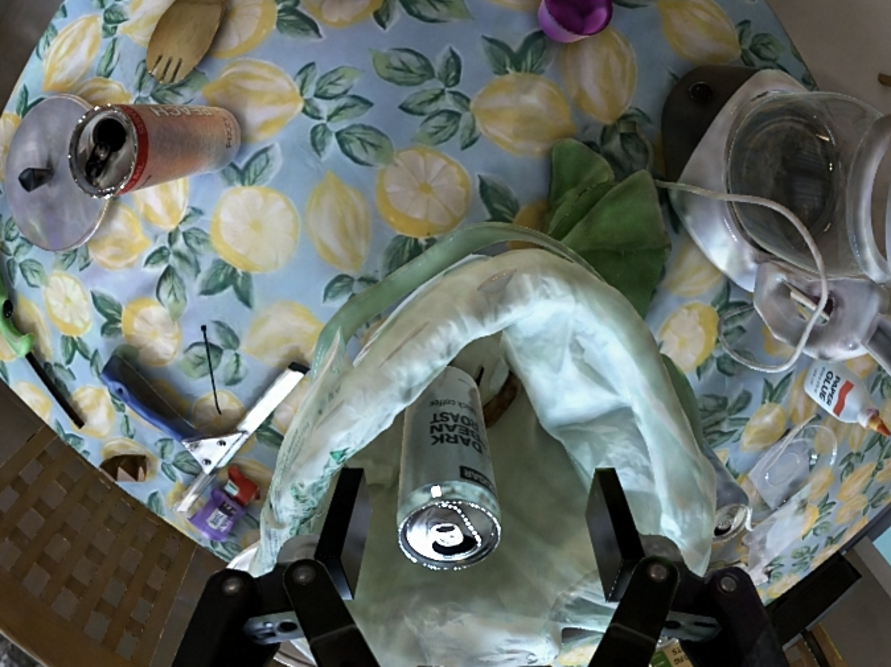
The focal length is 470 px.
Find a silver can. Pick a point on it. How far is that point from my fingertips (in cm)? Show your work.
Where the fingertips would meet: at (480, 473), depth ≈ 15.5 cm
Silver can: at (463, 499), depth ≈ 22.6 cm
Forward = object depth - fingertip depth = 22.6 - 15.5 = 7.1 cm
Right of the fingertips ≈ -0.7 cm
Down from the fingertips ≈ 2.9 cm
Straight-line distance = √(forward² + right² + down²) = √(7.1² + (-0.7)² + 2.9²) = 7.7 cm
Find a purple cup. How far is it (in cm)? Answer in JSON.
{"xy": [573, 13], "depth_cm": 29.9}
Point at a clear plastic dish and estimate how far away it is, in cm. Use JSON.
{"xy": [808, 448], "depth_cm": 52.6}
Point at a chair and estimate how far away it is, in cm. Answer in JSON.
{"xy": [62, 646], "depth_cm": 43.0}
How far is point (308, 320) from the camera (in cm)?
40.4
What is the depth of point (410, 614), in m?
0.269
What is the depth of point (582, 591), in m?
0.255
